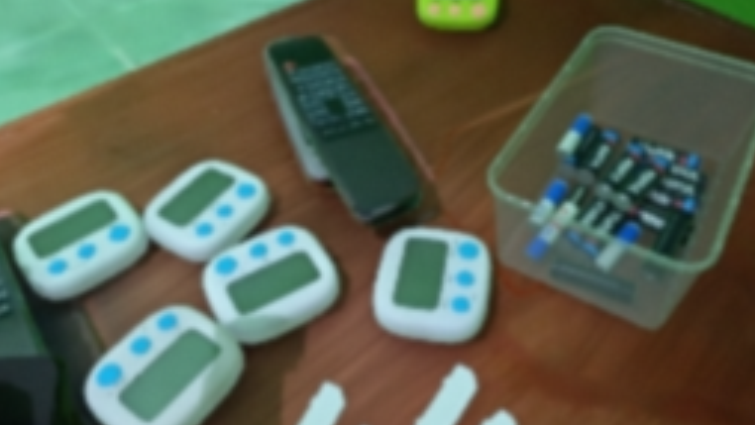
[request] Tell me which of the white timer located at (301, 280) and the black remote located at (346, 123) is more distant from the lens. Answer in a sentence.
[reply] I think the black remote.
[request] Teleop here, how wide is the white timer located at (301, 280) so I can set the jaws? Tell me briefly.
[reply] Somewhere near 0.073 metres.
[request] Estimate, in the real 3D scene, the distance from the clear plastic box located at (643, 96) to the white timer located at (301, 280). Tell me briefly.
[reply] Roughly 0.285 metres.
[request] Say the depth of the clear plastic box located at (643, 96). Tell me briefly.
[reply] Close to 0.510 metres.
